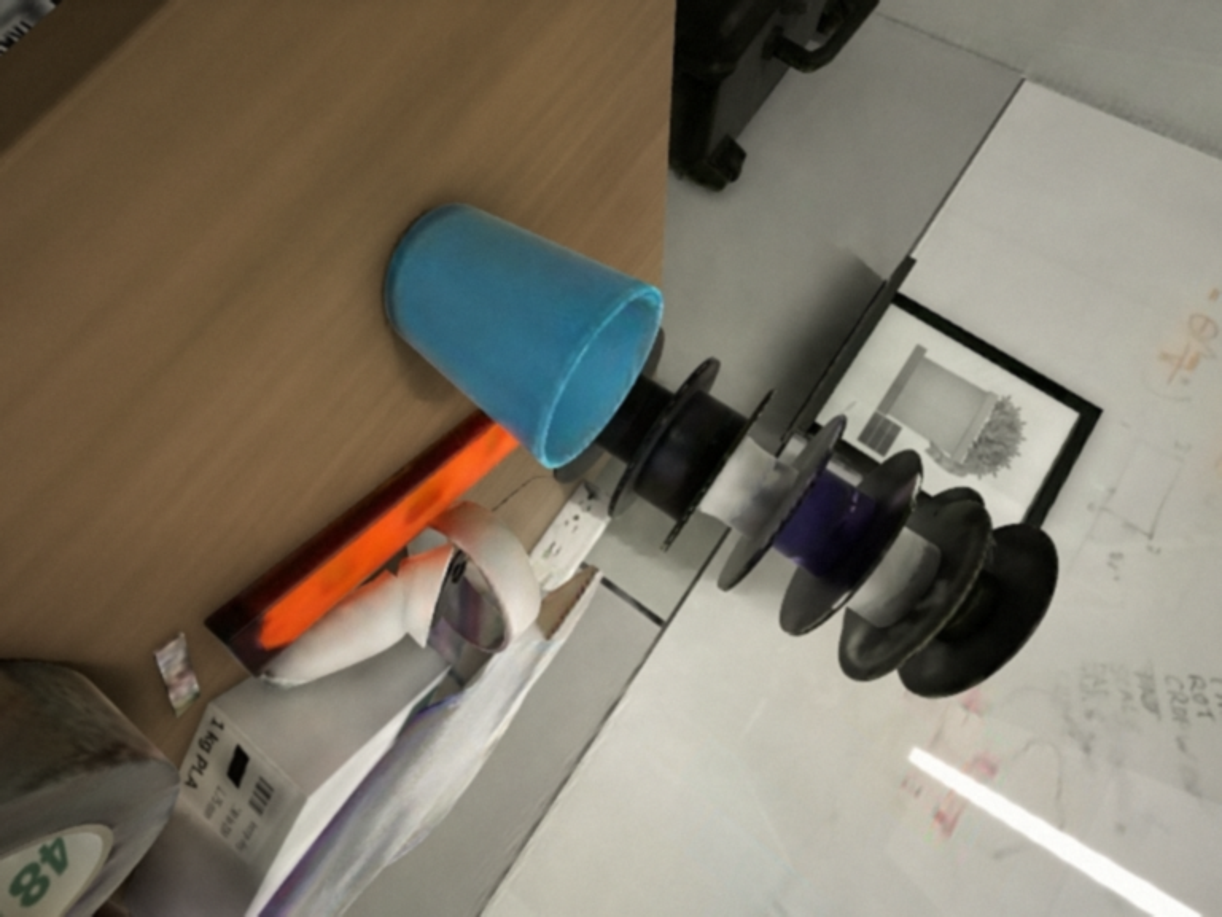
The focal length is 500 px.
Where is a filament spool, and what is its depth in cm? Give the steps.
Position in the image: (899, 616)
Opposite edges: (840, 665), (968, 500)
Size in pixels = sqrt((968 - 840)^2 + (665 - 500)^2) = 209 px
Real size: about 19.7 cm
Depth = focal length * real size / size in pixels = 500 * 19.7 / 209 = 47.1 cm
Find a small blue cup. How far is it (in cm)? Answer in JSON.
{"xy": [524, 341], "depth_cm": 15.8}
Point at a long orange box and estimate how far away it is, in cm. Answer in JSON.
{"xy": [419, 483], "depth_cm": 25.9}
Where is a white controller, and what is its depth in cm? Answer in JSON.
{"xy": [438, 580], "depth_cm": 26.0}
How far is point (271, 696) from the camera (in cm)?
25.1
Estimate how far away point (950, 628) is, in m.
0.47
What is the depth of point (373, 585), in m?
0.26
